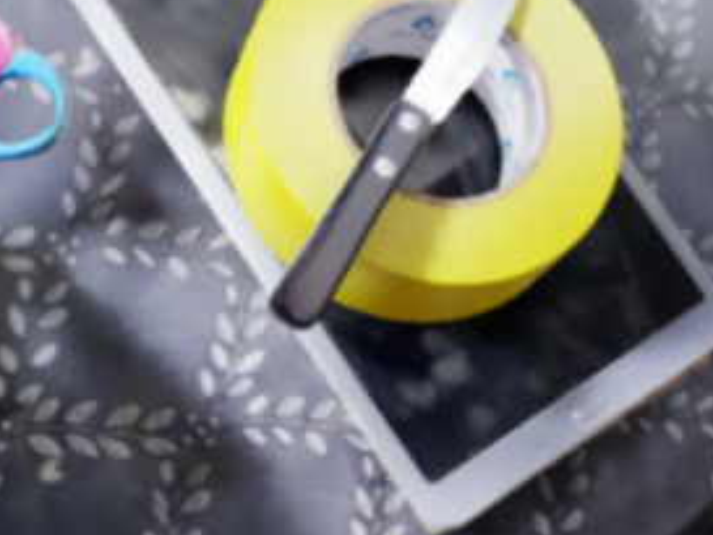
Q1. Next, the distance between the tablet located at column 643, row 290 and the black handled knife located at column 317, row 267. (in centimetres) Tell me briefly.
A1. It comes to 15.5 centimetres.

Q2. The tablet located at column 643, row 290: more than 50 centimetres from the lens or not? (yes/no)
A2. Yes

Q3. What's the distance to the black handled knife located at column 317, row 267 from the camera position? (in centimetres) Tell me briefly.
A3. The depth is 49.9 centimetres.

Q4. Is the spot at pixel column 437, row 189 at less than 40 centimetres from the camera? (yes/no)
A4. No

Q5. How far is the yellow packing tape roll located at column 575, row 160 from where the picture was taken? (in centimetres) Tell me briefly.
A5. Around 55.5 centimetres.

Q6. I'm trying to figure out if the spot at pixel column 244, row 71 or the spot at pixel column 698, row 439 is closer to the camera. Which? Tell me briefly.
A6. The spot at pixel column 244, row 71.

Q7. What distance separates the spot at pixel column 327, row 455 from the yellow packing tape roll located at column 575, row 160? (in centimetres) Tell me briefly.
A7. I get 14.4 centimetres.

